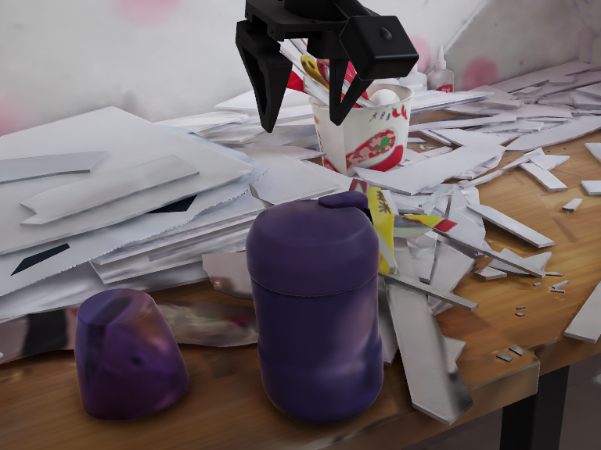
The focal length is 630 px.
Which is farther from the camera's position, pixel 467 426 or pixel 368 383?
pixel 467 426

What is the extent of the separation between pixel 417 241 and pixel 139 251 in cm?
23.8

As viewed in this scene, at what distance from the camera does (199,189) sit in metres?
0.570

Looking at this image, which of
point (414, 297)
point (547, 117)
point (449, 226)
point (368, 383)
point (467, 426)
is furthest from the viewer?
point (467, 426)

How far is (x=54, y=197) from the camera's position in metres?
0.569

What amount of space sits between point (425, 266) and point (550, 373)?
0.519 feet

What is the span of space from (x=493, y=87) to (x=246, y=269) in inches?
27.86

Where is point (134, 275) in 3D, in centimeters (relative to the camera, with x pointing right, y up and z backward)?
(-13.5, -4.1, -51.6)

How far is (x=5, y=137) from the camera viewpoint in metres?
0.743

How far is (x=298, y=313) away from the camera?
1.099 feet

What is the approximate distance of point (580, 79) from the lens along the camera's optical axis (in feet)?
3.434

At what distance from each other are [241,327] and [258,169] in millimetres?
204

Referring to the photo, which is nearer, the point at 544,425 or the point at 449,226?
the point at 449,226

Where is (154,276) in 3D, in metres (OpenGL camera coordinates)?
(-0.121, -0.043, -0.525)

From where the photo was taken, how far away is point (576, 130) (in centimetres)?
86.6

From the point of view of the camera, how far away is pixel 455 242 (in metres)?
0.572

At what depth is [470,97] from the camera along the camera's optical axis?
0.922 m
